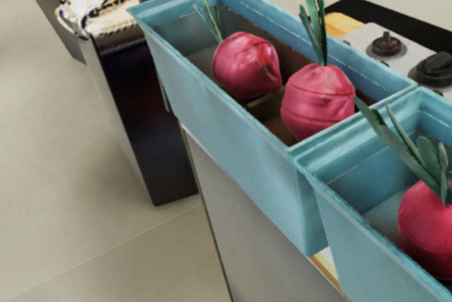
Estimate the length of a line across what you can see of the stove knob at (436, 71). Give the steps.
Physical size ≈ 3.5 cm
Endpoints: (431, 55), (441, 86)
Size in pixels = √((441 − 431)² + (86 − 55)²) = 33 px
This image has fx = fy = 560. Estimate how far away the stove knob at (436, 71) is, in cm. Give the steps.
Distance from the camera = focal length × physical size ÷ size in pixels = 560 × 3.5 ÷ 33 = 59.4 cm
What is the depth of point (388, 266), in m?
0.281
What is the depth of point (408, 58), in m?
0.644
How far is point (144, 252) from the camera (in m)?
1.242
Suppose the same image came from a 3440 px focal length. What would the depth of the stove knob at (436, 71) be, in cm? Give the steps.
Distance from the camera = focal length × physical size ÷ size in pixels = 3440 × 3.5 ÷ 33 = 364.8 cm
